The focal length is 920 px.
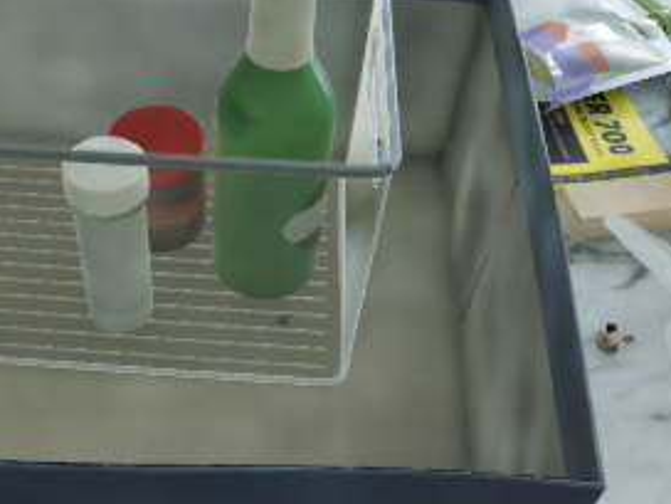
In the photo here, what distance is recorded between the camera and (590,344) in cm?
43.5

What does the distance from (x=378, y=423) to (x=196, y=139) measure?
0.491 feet

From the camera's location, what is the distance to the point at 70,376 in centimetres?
38.8

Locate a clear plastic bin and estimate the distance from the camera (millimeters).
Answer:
[11, 260], 338 millimeters

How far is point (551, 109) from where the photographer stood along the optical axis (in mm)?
550

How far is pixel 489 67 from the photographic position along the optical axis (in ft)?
1.397

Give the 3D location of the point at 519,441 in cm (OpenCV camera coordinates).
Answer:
(6.3, 6.6, 32.4)

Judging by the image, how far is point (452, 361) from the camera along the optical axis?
0.417 metres

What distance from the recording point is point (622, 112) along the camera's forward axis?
555 millimetres

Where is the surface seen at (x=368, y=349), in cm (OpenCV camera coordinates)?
(1.4, 4.5, 41.6)

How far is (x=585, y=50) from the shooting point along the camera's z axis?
1.803ft

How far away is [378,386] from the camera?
40.3 centimetres

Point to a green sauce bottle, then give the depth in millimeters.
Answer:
(275, 100), 351 millimeters
